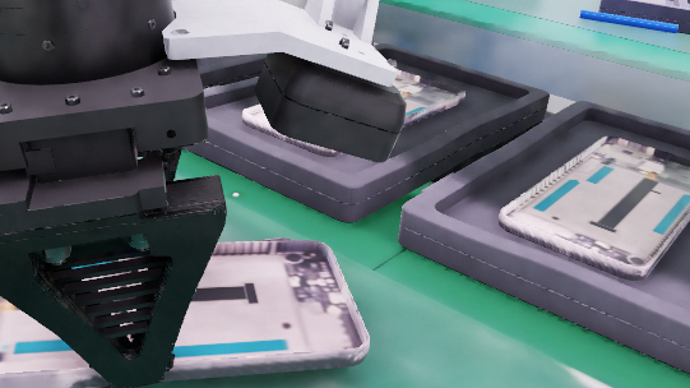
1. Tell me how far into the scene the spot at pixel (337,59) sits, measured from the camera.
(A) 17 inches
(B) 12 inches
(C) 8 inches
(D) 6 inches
(C) 8 inches
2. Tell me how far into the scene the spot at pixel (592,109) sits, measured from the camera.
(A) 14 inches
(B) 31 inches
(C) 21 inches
(C) 21 inches
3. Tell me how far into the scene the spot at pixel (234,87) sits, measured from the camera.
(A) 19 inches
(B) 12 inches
(A) 19 inches
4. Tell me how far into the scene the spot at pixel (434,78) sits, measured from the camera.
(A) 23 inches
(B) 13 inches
(A) 23 inches
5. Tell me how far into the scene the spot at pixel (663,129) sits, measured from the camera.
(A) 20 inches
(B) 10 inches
(A) 20 inches
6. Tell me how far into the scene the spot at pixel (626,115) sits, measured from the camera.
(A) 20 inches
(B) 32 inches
(A) 20 inches
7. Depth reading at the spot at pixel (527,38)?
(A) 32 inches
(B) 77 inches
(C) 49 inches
(A) 32 inches
